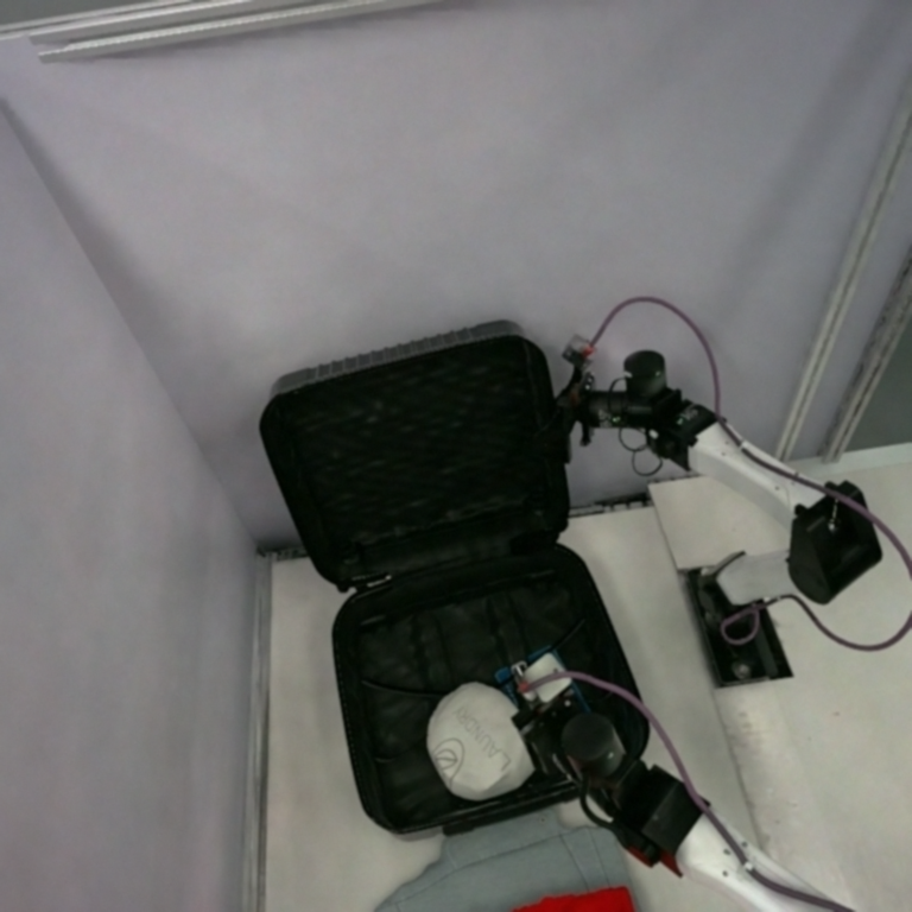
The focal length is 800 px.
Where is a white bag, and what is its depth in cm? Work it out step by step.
Position in the image: (468, 757)
Endpoints: (461, 686), (491, 796)
Size in pixels = √((491 - 461)² + (796 - 686)²) = 114 px
Real size ≈ 16.2 cm
Depth = focal length · real size / size in pixels = 800 · 16.2 / 114 = 113.7 cm
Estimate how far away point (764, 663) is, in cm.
126.6
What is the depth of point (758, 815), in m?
1.148
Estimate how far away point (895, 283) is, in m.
1.157
